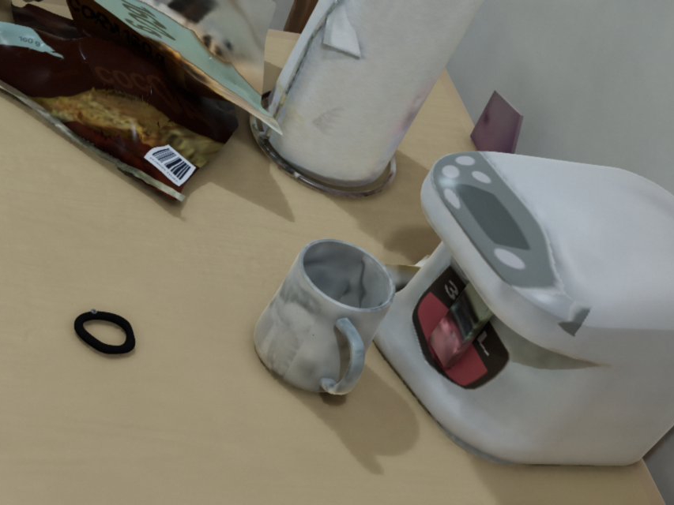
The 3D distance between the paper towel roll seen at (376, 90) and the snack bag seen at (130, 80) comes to 0.24 meters.
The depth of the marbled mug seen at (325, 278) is 1.93 meters.
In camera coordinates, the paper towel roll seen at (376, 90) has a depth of 2.06 meters.
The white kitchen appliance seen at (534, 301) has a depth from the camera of 1.77 meters.
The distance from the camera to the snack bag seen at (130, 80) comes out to 2.03 meters.
